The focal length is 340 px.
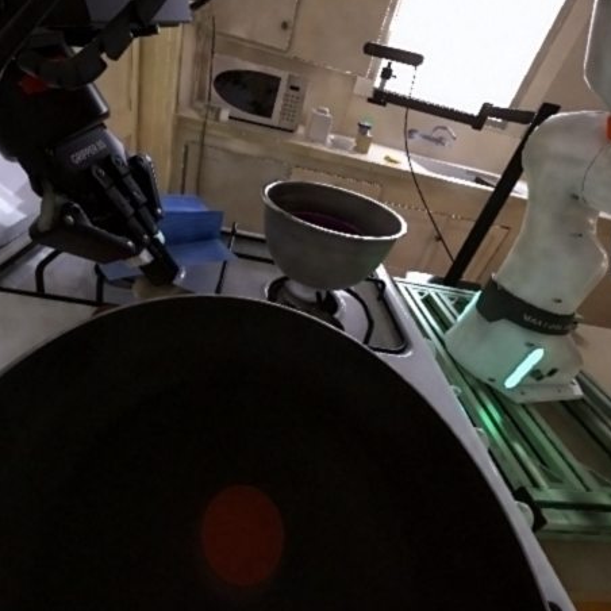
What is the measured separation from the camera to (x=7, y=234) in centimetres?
36.5

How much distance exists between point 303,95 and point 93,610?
72.78 inches

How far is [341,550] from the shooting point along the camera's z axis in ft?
0.651

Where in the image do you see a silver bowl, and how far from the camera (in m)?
[341,269], 0.366 m

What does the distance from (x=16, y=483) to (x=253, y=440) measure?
0.392 ft

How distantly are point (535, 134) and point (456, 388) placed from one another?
378 mm

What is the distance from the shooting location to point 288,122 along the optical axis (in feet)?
5.395

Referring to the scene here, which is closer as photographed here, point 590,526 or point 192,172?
point 590,526

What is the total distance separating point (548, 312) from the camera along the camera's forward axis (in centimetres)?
50.5

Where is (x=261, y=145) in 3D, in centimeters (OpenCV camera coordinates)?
(-20.8, -74.3, 148.6)

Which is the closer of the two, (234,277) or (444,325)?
(234,277)

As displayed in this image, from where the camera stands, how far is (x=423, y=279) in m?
0.900

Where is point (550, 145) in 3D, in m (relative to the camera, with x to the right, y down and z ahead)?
(0.326, -0.221, 0.469)

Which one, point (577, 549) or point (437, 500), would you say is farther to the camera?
point (577, 549)

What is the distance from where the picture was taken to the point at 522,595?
182mm

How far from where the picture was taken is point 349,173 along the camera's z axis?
161.7cm

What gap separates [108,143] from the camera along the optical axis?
0.236 m

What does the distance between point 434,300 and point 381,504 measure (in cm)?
60.4
